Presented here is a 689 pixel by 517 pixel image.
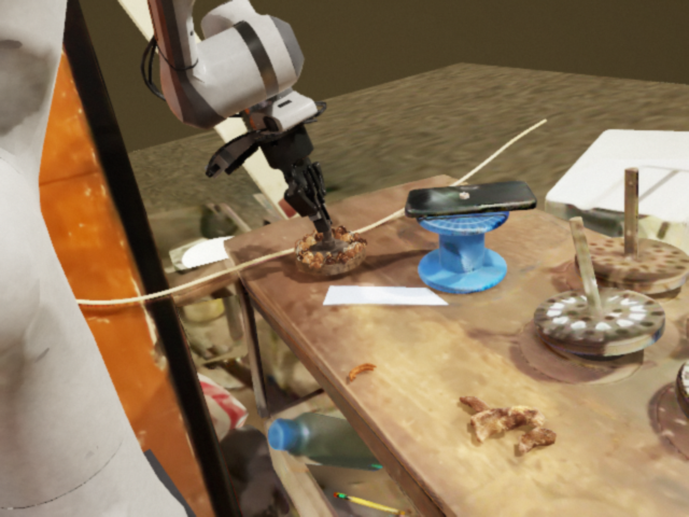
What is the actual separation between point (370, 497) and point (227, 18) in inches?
33.84

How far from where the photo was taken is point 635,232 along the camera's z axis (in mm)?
762

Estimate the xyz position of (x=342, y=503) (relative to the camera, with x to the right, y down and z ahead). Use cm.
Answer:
(-0.3, 46.4, 104.4)

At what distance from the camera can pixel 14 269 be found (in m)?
0.262

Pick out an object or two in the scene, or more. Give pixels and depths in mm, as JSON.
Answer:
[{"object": "black phone", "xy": [429, 201], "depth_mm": 818}, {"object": "stator", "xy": [332, 245], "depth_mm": 913}, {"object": "white strip", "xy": [416, 293], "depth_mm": 826}, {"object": "blue spool", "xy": [473, 268], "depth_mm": 830}]

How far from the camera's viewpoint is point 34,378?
0.335 meters

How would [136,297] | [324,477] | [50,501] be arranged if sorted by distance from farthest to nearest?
[324,477] > [136,297] > [50,501]

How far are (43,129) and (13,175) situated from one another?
0.059 metres

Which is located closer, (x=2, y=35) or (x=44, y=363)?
(x=2, y=35)

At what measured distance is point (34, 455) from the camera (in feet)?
1.197

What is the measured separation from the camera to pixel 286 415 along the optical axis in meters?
1.099

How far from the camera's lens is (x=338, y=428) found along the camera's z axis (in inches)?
39.21

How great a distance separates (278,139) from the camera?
0.809 m

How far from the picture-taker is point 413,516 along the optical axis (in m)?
1.003

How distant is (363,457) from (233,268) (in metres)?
0.429

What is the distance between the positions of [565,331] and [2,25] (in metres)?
0.605

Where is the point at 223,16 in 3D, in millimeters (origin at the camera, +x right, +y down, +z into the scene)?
(-160, -318, 725)

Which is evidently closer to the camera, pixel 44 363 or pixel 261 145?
pixel 44 363
